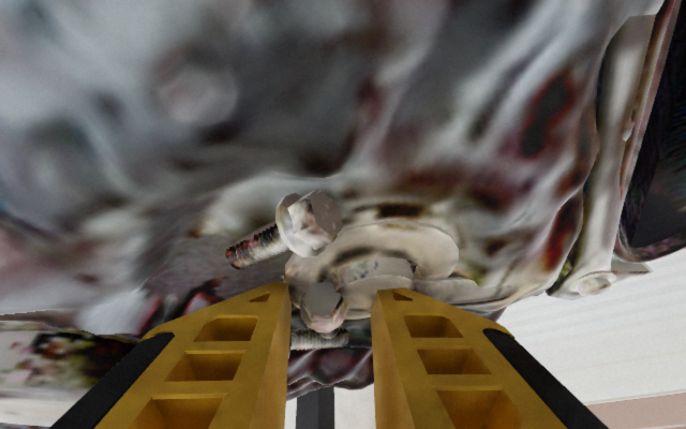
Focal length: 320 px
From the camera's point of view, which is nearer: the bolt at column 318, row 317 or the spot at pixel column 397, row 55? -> The spot at pixel column 397, row 55
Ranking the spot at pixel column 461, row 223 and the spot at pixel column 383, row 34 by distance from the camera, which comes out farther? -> The spot at pixel column 461, row 223
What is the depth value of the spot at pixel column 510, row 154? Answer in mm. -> 68 mm
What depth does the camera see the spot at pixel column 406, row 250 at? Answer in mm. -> 81 mm
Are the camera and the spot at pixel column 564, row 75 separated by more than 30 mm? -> Yes
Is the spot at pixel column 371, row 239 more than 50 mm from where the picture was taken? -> Yes
